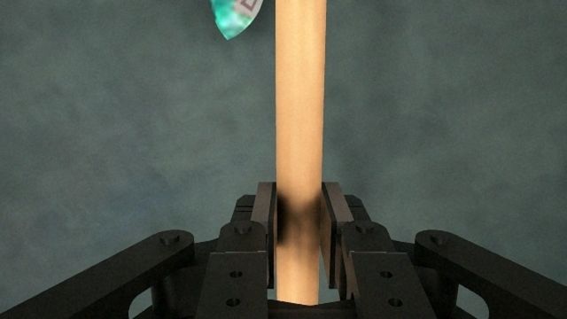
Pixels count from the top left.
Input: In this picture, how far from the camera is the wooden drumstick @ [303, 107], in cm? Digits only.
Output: 13.2
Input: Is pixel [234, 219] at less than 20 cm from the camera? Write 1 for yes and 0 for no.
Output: 1
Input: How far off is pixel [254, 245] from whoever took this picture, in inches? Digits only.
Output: 4.1
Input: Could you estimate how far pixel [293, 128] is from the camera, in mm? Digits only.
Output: 134
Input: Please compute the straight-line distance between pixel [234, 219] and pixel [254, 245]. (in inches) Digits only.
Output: 1.1
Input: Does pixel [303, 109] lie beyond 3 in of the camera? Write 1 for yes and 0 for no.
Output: 1
